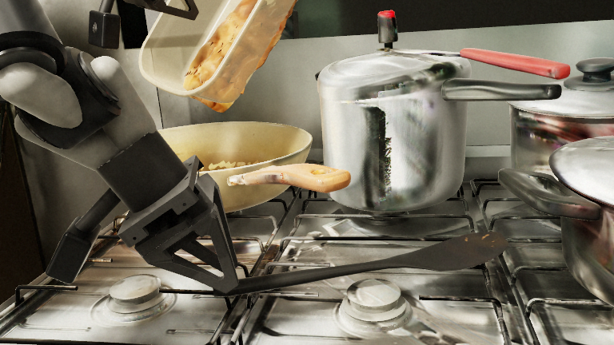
The spot at pixel (382, 152) from the silver pressure cooker at (373, 141), distance in millimetres?
Answer: 16
The spot at pixel (506, 195) from the silver cookware at (384, 60), distance in millimetres?
Answer: 303
The dark cooking utensil at (441, 259) from the spot at pixel (223, 141), distance in millimetres?
Answer: 490
The spot at pixel (141, 116) from the spot at pixel (608, 136), distance in millimetres?
Answer: 450
The spot at pixel (466, 208) from the spot at pixel (572, 115), distance in millimetres?
Answer: 185
I'd like to know how much farther the silver pressure cooker at (373, 141) is than the dark cooking utensil at (441, 259) from where the camera is. (Unit: millimetres)
Answer: 109
Which sits further from the lens, the spot at pixel (223, 141) or the spot at pixel (466, 208)?
Answer: spot at pixel (223, 141)
What's the depth to the silver cookware at (384, 60) in millimetres?
Answer: 664
